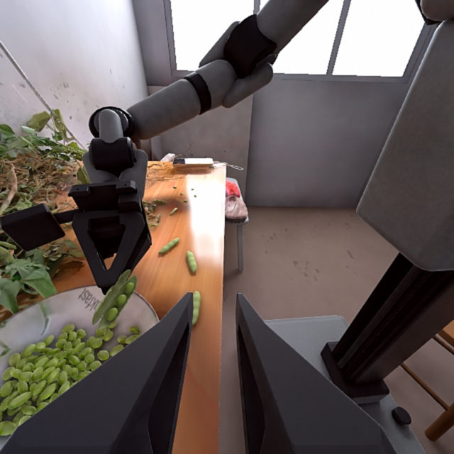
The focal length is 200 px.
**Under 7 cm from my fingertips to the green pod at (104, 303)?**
No.

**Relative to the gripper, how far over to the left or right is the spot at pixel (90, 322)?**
Left 16.8 cm.

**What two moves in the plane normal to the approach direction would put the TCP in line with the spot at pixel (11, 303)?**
Left 25.2 cm and down 10.0 cm.

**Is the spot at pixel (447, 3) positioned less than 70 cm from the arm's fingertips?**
Yes.

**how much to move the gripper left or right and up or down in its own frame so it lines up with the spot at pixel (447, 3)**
Right 24.8 cm and up 21.8 cm.

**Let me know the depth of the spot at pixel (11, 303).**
Around 24.5 cm.

